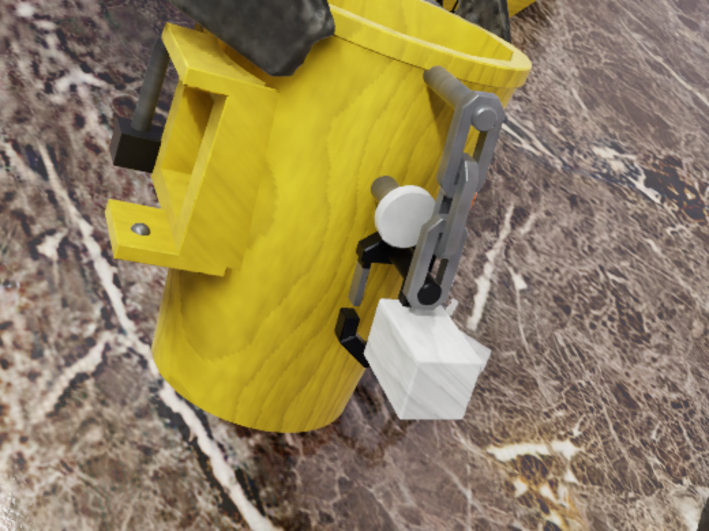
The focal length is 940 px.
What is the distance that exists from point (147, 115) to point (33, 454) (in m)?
0.119

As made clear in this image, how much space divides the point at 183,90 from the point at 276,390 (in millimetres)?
64

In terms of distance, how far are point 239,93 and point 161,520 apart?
15.3cm

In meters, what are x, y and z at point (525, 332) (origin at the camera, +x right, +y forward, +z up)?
(0.069, 0.378, -0.027)

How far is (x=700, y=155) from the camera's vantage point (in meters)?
0.523

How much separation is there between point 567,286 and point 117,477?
21.5 centimetres

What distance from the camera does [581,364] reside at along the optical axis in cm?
37.9

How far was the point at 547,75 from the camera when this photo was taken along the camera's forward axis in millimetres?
515

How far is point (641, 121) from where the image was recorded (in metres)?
0.522

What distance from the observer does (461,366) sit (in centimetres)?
15.0

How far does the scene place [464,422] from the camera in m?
0.336

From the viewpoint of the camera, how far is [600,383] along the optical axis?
376mm

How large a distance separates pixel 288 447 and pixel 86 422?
0.206 feet

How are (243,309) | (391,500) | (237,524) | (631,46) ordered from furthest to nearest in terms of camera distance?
(631,46), (391,500), (237,524), (243,309)

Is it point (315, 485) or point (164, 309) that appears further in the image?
point (315, 485)

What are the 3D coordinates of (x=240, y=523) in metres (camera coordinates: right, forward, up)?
(-0.034, 0.279, -0.076)

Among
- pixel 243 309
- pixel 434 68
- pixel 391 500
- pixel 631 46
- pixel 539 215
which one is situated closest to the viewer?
pixel 434 68

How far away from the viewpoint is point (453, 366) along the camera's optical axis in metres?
0.149

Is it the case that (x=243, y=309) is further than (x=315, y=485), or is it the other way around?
(x=315, y=485)

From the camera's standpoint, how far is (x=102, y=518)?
26.5 cm

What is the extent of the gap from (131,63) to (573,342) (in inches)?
8.48

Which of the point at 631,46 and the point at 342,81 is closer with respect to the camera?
the point at 342,81

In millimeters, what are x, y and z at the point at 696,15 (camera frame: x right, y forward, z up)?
(236, 646, 173)
